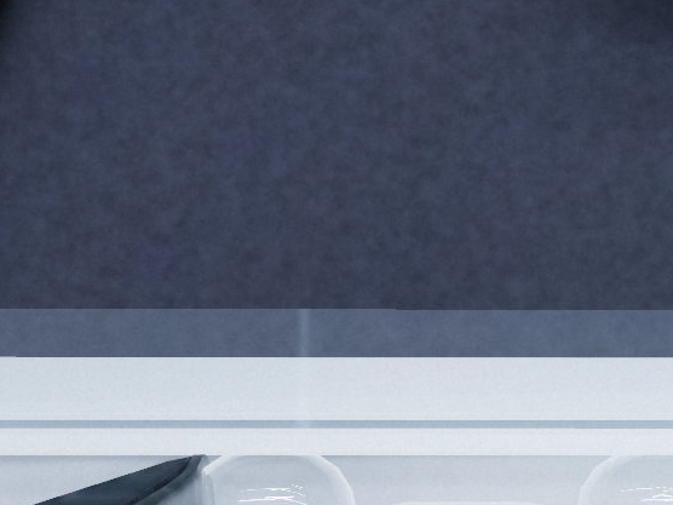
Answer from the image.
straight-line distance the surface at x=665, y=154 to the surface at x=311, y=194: 3.8 cm
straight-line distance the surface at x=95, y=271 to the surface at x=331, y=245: 2.5 cm
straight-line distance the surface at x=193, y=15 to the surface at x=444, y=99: 2.9 cm
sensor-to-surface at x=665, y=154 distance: 14.1 cm
